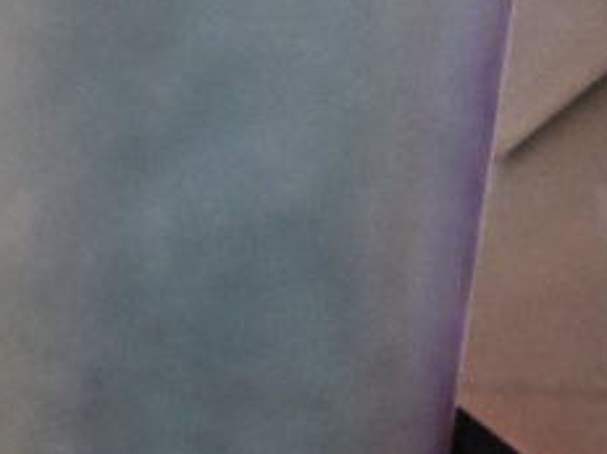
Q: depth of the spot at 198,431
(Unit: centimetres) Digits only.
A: 10.7
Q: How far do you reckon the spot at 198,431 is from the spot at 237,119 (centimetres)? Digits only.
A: 3.2
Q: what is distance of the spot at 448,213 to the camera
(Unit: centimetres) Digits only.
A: 9.8
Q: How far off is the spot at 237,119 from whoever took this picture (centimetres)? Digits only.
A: 9.0
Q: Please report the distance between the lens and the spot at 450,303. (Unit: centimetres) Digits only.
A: 10.3
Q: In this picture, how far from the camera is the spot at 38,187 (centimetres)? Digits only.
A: 9.1
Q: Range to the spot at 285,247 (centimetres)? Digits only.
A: 9.8
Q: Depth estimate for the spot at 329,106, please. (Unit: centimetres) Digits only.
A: 9.1
